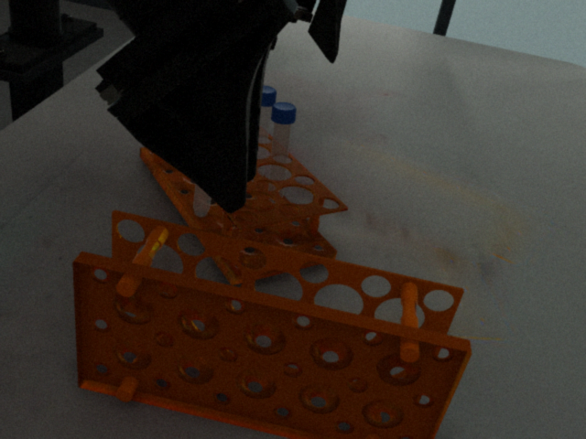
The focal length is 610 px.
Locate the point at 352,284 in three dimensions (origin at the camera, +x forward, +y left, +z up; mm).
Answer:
(371, -36, -40)

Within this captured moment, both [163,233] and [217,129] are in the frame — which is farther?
[163,233]

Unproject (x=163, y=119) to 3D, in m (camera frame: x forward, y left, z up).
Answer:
(0.309, 0.065, 0.051)

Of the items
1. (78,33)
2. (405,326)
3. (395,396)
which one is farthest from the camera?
(78,33)

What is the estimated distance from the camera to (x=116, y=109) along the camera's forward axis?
0.949ft

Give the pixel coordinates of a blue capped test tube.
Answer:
(281, 147)

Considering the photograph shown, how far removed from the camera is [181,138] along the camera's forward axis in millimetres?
315

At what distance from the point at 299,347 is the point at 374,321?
4.7 centimetres

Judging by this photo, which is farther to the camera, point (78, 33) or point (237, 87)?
point (78, 33)

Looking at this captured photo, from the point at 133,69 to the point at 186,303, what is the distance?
0.13m

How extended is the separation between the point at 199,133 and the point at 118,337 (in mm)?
139

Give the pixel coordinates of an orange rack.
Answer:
(330, 329)

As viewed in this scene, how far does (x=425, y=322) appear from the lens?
377 millimetres

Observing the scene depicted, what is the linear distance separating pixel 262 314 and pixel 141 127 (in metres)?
0.12

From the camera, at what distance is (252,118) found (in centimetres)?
34.1

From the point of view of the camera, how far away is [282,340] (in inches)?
13.55

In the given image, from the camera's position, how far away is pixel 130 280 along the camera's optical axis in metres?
0.33

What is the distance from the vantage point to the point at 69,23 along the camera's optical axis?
887 millimetres

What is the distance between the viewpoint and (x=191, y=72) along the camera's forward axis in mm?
275
